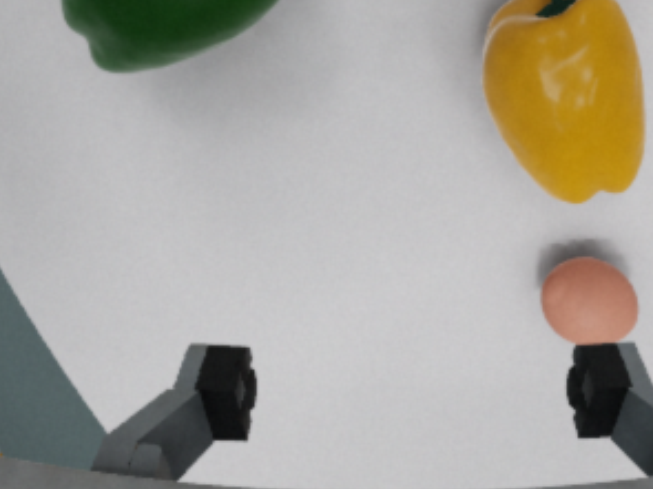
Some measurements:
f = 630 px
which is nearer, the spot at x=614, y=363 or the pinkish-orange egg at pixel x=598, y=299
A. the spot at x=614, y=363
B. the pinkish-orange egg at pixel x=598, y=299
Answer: A
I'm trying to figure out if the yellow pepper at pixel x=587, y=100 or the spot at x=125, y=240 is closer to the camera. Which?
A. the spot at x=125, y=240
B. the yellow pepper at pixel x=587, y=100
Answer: B
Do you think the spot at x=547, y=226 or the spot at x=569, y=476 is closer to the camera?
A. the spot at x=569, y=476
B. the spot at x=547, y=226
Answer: B
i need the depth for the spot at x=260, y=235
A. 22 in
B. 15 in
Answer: B
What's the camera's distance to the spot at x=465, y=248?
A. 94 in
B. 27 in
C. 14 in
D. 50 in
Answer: C
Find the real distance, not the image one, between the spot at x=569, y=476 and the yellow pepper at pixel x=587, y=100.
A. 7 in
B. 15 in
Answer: B
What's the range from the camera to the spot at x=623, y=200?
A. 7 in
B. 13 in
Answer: B
